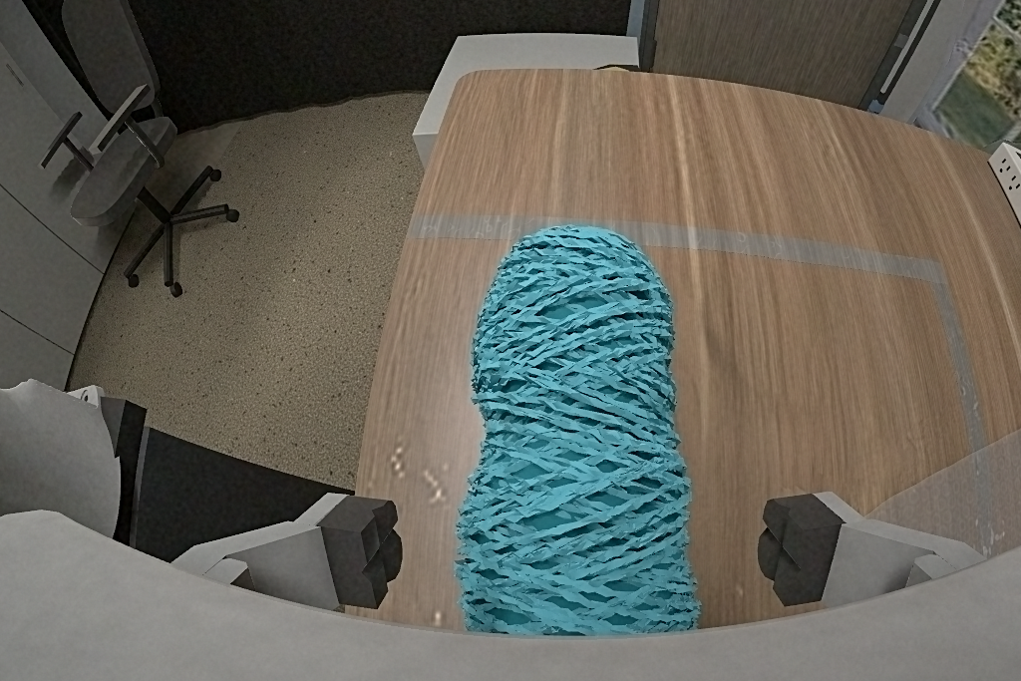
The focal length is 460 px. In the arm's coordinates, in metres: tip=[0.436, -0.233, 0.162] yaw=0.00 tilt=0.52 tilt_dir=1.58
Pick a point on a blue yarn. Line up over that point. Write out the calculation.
Blue yarn: at (553, 305)
Spot straight below the gripper: (577, 532)
Error right in the picture ≈ -0.010 m
Error up in the picture ≈ 0.097 m
Picture right, in the arm's axes = (cos(yaw), sin(yaw)) = (cos(0.00), sin(0.00)) = (1.000, 0.000)
Picture up, in the arm's axes = (-sin(yaw), cos(yaw)) = (0.000, 1.000)
Move = error right × picture right + error up × picture up = -0.010 × (1.000, 0.000) + 0.097 × (0.000, 1.000) = (-0.010, 0.097) m
Goal = tip + move = (0.436, -0.233) + (-0.010, 0.097) = (0.426, -0.136) m
Length of the move = √((-0.010)² + 0.097²) = 0.098 m
Lined up before moving (within 0.02 m)? 0.098 ≥ 0.02, so no
